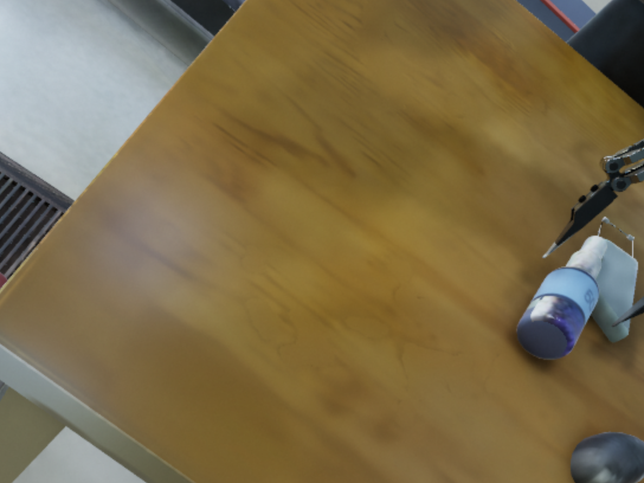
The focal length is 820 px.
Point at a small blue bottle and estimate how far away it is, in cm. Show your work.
Position in the image: (562, 292)
Edges: (535, 356), (581, 267)
Span in pixels = √((581 - 535)² + (356 - 267)²) = 100 px
Real span ≈ 7.2 cm
Depth = focal length · real span / span in pixels = 820 · 7.2 / 100 = 59.0 cm
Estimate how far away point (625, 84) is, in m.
0.818
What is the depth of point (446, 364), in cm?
53.6
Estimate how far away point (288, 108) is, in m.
0.568
